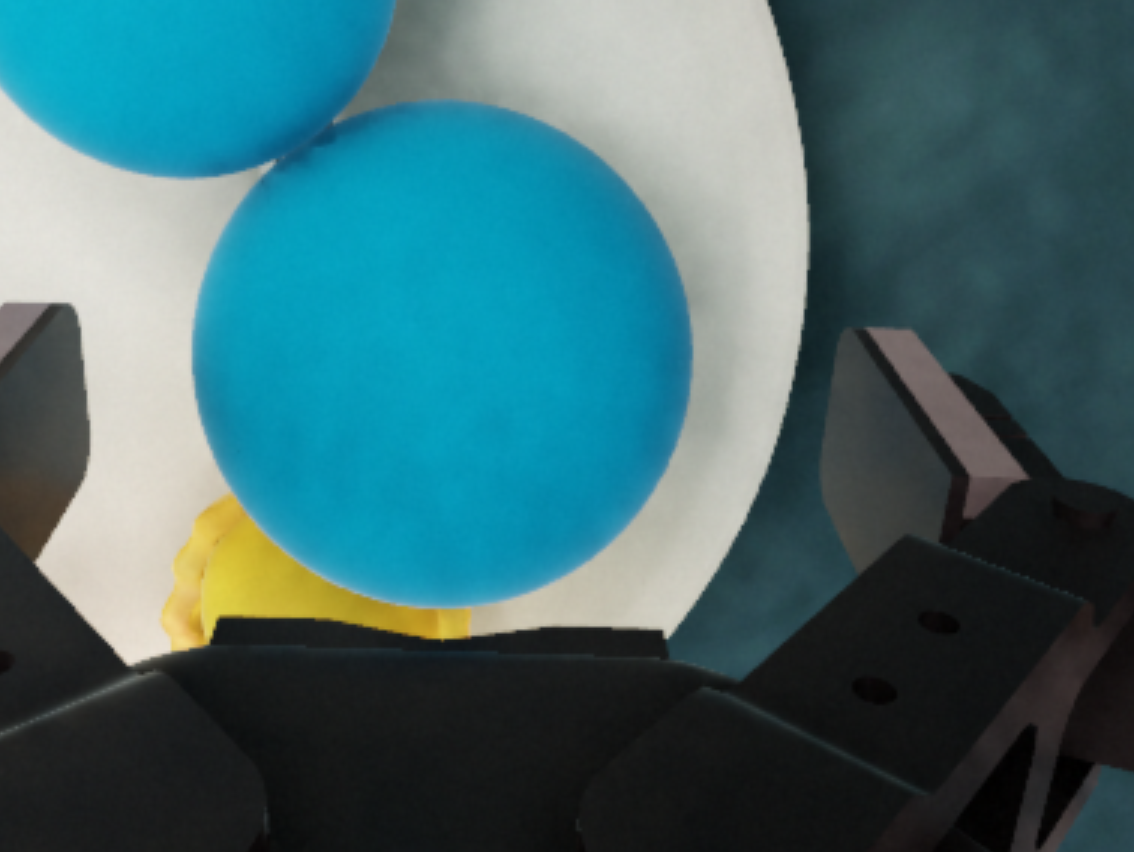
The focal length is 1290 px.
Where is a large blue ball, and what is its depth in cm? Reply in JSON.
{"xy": [445, 406], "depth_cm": 13.2}
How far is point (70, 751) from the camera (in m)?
0.06
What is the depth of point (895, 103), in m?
0.18
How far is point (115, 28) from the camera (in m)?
0.13
